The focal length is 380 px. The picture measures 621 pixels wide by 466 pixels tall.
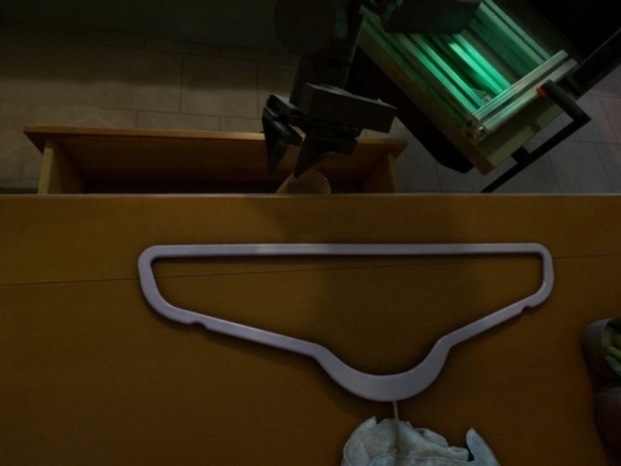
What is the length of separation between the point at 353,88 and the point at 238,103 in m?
0.825

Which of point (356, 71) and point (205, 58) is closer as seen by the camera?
point (356, 71)

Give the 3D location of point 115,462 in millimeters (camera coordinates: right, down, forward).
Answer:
(-147, 174, 285)

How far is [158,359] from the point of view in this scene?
31.6 centimetres

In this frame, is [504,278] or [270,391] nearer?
[270,391]

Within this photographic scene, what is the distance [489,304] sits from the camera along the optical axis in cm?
39.7

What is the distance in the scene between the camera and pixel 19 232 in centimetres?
32.9

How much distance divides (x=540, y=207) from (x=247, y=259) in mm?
359

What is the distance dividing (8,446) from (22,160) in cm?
125.0

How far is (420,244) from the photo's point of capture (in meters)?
0.398

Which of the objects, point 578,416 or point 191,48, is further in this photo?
point 191,48

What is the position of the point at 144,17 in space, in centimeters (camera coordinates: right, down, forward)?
(-61.1, -79.1, 138.4)

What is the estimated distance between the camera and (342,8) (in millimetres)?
332

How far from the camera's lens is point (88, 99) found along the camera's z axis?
1350mm

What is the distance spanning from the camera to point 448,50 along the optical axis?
2.064 ft

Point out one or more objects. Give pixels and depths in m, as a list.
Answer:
- metal measuring cups [591, 346]: 0.388 m
- hanger [374, 383]: 0.329 m

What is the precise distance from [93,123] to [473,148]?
1270 millimetres

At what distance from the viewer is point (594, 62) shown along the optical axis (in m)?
0.656
